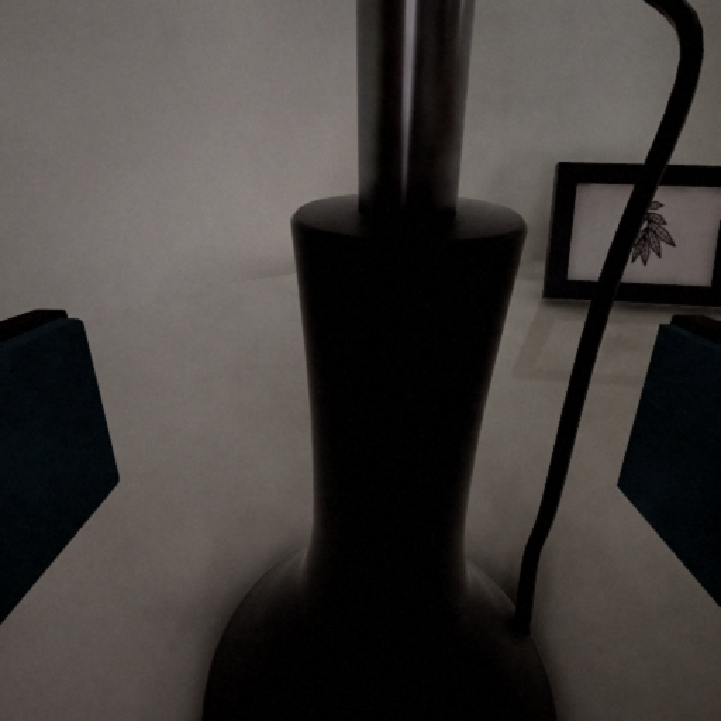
Is the spot at pixel 299,393 on the left or right of the gripper as seen in the photo? Reply in plain English. For the spot at pixel 299,393, it's left.
Is the spot at pixel 610,233 on the left or right of the gripper as seen in the photo? Reply in plain English. For the spot at pixel 610,233, it's right.
Is the spot at pixel 617,716 on the left or right of the gripper as seen in the photo? Reply in plain English. For the spot at pixel 617,716, it's right.
Range to the spot at pixel 610,233? Reply in plain English. Roughly 38.5 centimeters from the viewpoint.
In the gripper frame, how far must I translate up or down so I'm aligned with the spot at pixel 617,716? Reply in plain English. Moving 10.9 centimeters down aligns it.
